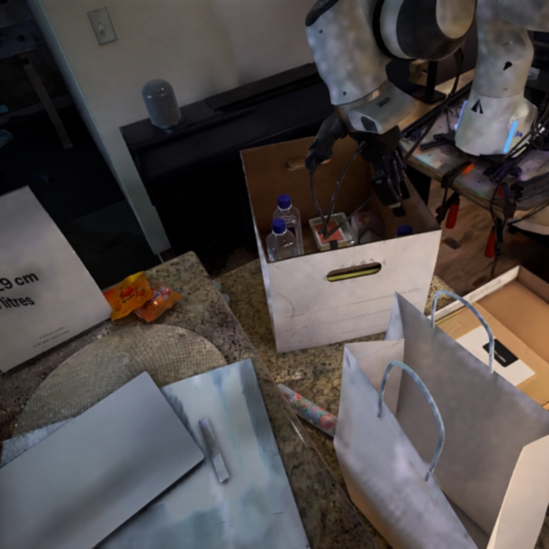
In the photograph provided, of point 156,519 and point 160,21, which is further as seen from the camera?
point 160,21

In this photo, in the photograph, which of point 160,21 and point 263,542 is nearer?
point 263,542

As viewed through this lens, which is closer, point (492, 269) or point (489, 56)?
point (489, 56)

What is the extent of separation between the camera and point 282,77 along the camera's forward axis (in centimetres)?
195.3

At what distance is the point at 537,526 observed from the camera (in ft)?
1.56

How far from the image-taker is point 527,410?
401mm

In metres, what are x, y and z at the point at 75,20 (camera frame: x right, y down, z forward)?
(-0.755, -0.964, 1.657)

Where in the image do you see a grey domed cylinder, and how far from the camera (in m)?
(161, 116), 1.748 m

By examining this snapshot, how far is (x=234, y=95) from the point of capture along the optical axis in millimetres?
1898

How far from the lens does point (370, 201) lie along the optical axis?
3.750 ft

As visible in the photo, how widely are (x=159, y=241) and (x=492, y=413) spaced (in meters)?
2.20

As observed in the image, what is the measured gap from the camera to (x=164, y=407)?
71.7 cm

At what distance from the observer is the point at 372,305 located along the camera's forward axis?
33.79 inches

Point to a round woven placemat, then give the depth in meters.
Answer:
[68,394], 0.774 meters

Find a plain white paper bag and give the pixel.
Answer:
(434, 485)

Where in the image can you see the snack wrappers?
[168, 300]

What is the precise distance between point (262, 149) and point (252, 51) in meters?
1.30

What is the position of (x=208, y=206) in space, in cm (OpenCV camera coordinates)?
(-34.6, -35.3, 228.3)

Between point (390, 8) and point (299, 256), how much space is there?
374mm

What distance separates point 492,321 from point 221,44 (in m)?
1.72

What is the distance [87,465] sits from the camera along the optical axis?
0.67 m
